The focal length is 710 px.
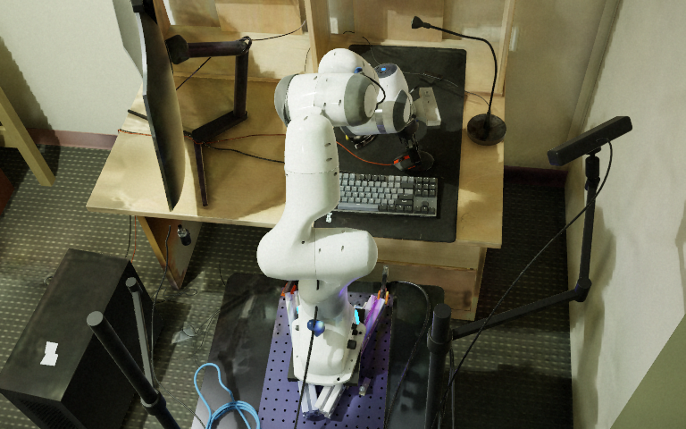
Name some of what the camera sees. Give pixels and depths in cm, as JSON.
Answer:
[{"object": "computer monitor", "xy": [146, 29], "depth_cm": 177.5}, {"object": "black gooseneck lamp", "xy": [483, 130], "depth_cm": 218.5}]

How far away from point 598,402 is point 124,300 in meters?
1.530

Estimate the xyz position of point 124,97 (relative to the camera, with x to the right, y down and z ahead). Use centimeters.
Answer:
(-92.8, -49.5, 302.8)

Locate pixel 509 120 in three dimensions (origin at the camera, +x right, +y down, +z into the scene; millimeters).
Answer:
(648, -366, 2771)

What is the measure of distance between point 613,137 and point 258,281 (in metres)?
1.033

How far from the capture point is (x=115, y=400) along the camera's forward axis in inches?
95.44

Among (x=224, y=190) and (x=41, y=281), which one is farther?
(x=41, y=281)

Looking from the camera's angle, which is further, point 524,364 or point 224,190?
point 524,364

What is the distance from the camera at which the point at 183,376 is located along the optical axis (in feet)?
8.542

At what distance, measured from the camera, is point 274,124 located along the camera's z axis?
2.287m

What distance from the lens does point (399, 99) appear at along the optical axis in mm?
1819

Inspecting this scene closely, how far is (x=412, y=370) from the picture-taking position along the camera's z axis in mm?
1782

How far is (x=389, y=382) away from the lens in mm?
1768

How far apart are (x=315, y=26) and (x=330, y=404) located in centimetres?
117.7

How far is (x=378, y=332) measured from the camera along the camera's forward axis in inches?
72.31

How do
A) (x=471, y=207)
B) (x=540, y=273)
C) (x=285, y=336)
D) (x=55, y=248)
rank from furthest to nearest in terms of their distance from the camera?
(x=55, y=248) > (x=540, y=273) > (x=471, y=207) > (x=285, y=336)

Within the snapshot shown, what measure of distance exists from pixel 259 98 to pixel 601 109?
1150 millimetres

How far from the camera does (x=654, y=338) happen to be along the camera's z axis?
1618mm
